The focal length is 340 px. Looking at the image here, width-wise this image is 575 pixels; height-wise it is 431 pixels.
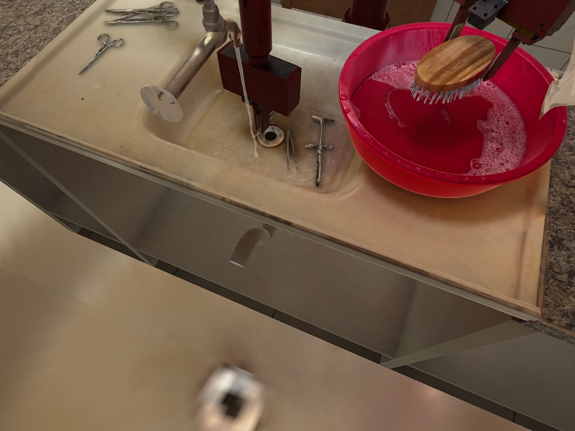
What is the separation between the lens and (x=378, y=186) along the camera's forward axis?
0.565 meters

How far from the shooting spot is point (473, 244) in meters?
0.515

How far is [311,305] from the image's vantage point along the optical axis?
1.138m

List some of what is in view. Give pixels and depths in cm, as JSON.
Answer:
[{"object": "wooden scrub brush", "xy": [459, 59], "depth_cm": 46.9}, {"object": "silver metal syringe", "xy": [318, 179], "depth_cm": 67.7}, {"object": "silver ring handled forceps", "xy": [94, 56], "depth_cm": 72.3}]

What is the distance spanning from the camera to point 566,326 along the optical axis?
451 mm

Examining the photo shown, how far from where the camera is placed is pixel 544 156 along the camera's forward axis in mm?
468

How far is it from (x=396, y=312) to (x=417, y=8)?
173.7 centimetres

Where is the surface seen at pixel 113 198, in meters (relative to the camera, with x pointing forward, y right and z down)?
(1.067, -0.541, -0.053)

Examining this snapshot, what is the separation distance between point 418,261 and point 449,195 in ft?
0.365

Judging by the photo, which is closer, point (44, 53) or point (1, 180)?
point (44, 53)

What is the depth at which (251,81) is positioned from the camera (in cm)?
58.5

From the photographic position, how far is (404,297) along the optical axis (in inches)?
45.01

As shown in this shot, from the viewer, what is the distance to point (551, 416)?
0.979m

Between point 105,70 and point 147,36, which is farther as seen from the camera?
point 147,36

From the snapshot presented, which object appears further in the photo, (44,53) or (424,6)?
(424,6)

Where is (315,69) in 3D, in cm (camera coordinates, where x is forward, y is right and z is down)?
(73.0, 6.0, -31.2)

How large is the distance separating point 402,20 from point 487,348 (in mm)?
1838

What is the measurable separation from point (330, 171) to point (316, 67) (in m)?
0.228
